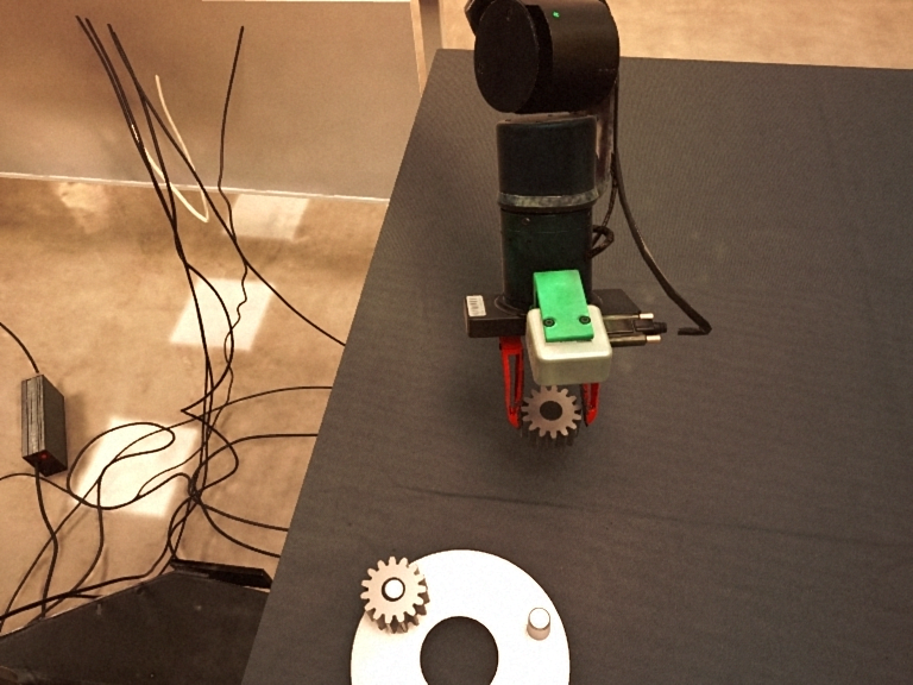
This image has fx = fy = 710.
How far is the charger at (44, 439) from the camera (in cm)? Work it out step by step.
Actual size ≈ 23.0 cm
Endpoints: (44, 375), (44, 476)
Size in the image = 476 − 375 = 101 px
Distance from the camera = focal length × actual size ÷ size in the image = 710 × 23.0 ÷ 101 = 161.7 cm
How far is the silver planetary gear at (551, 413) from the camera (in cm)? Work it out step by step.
Actual size ≈ 4.6 cm
Endpoints: (551, 389), (551, 455)
Size in the image = 455 − 389 = 66 px
Distance from the camera = focal length × actual size ÷ size in the image = 710 × 4.6 ÷ 66 = 49.5 cm
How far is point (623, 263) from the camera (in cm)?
64.4
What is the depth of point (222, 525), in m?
1.473
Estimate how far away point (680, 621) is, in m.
0.463
